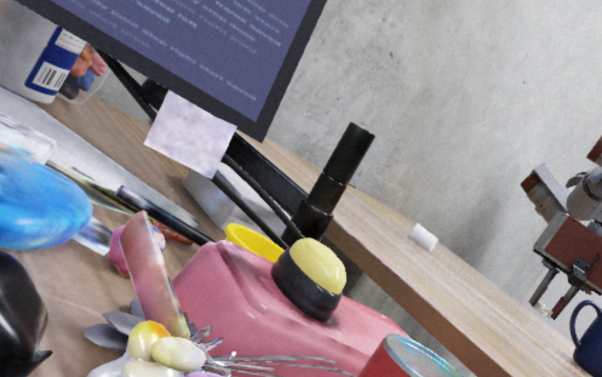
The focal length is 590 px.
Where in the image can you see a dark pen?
[124,196]

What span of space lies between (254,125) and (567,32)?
1350 millimetres

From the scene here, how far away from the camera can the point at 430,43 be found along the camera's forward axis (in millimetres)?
1404

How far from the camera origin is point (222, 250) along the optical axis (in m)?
0.47

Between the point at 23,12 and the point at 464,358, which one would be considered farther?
the point at 23,12

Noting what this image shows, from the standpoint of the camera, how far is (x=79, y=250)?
46.9 centimetres

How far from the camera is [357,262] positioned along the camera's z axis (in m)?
0.72

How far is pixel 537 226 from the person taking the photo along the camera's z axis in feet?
6.65

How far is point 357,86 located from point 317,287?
0.97 meters

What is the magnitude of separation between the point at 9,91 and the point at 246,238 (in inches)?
15.25

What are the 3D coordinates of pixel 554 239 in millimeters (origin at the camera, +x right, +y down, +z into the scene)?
(449, 90, 1016)

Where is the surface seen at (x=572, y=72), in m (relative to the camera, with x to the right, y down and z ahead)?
(0.821, -0.352, 1.740)

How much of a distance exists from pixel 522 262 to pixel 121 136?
163.5 cm

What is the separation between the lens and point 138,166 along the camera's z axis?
80.4cm

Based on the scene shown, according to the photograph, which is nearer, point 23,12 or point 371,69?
point 23,12

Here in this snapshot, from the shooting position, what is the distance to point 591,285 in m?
1.01

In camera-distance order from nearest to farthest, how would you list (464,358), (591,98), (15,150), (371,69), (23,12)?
1. (15,150)
2. (464,358)
3. (23,12)
4. (371,69)
5. (591,98)

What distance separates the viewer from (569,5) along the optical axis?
1.60 meters
